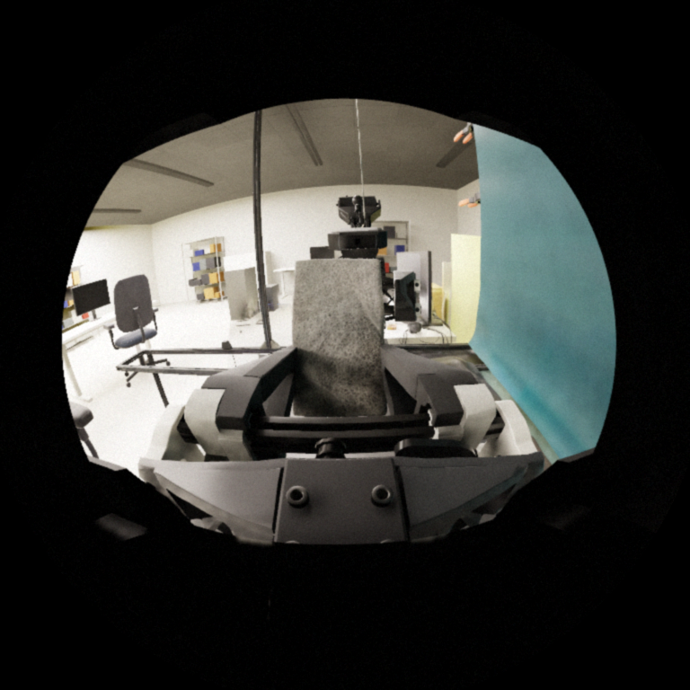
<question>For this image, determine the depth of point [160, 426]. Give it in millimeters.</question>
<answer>76 millimetres.</answer>
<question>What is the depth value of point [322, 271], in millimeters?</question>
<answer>159 millimetres.</answer>
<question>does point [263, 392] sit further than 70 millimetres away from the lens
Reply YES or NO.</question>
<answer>YES.</answer>
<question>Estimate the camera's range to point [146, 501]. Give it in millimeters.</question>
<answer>11 millimetres.</answer>
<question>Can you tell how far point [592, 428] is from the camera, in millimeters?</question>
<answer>255 millimetres.</answer>
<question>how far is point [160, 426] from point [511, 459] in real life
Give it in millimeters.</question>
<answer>127 millimetres.</answer>
